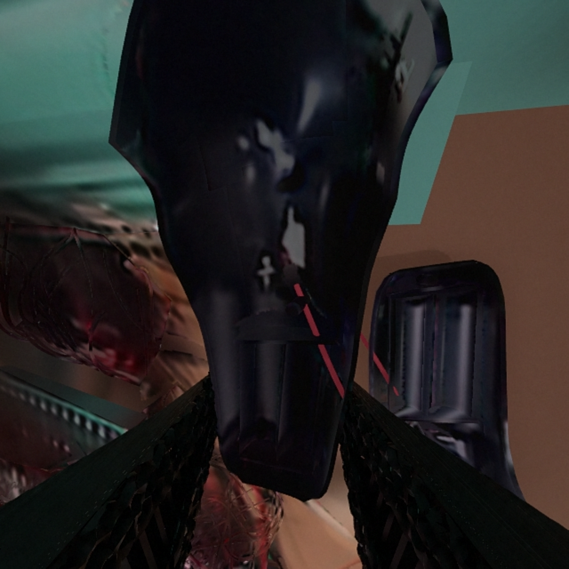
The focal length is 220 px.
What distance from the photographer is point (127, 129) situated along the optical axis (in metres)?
0.045

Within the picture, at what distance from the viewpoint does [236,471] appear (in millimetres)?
90

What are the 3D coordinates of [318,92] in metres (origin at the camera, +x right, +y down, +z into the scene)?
(0.010, -0.055, 0.062)

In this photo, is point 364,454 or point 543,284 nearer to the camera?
point 364,454

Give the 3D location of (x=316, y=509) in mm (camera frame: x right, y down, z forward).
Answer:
(19, 134, 129)

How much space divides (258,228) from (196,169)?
0.028m

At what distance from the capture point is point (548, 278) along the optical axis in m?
0.093

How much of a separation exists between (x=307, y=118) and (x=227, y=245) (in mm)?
49

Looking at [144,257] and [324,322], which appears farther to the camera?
[144,257]

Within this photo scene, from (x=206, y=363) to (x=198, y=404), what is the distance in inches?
2.69

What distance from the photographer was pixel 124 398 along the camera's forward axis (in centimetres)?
14.7

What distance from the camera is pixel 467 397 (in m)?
0.089

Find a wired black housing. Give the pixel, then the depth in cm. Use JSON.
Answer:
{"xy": [283, 259], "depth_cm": 8.8}

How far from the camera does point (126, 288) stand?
12.7 centimetres

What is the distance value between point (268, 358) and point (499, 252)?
0.360 feet

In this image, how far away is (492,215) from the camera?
0.306ft

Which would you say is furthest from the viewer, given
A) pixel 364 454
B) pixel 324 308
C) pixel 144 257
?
pixel 144 257

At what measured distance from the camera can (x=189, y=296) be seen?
0.070 meters
